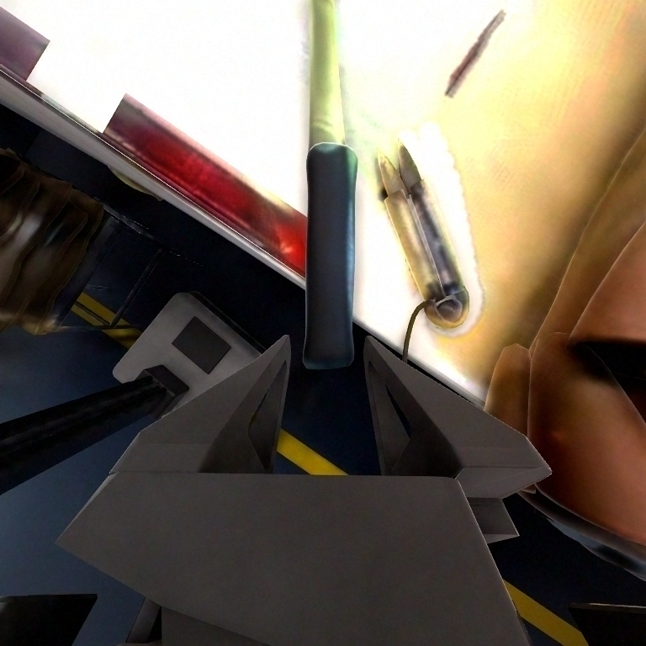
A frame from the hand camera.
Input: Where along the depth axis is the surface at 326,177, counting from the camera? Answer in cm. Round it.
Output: ~10 cm
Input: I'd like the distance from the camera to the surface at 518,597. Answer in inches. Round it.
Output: ~40 in
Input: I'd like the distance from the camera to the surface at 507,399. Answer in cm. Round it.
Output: ~10 cm
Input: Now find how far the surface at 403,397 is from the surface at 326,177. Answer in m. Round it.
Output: ~0.11 m
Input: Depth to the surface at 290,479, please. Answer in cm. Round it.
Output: ~4 cm
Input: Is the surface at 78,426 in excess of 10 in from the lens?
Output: Yes
